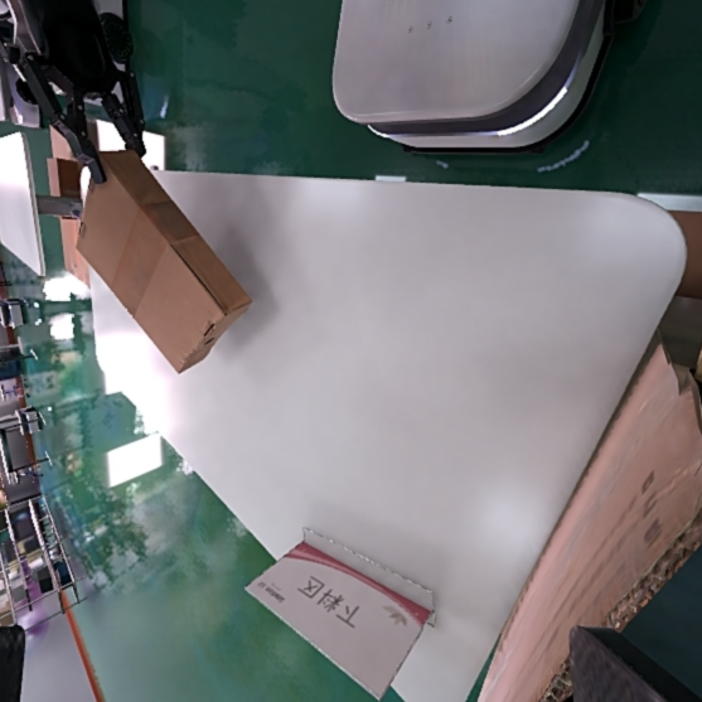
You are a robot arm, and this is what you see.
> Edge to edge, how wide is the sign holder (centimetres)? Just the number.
11.5
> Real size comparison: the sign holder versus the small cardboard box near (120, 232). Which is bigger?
small cardboard box
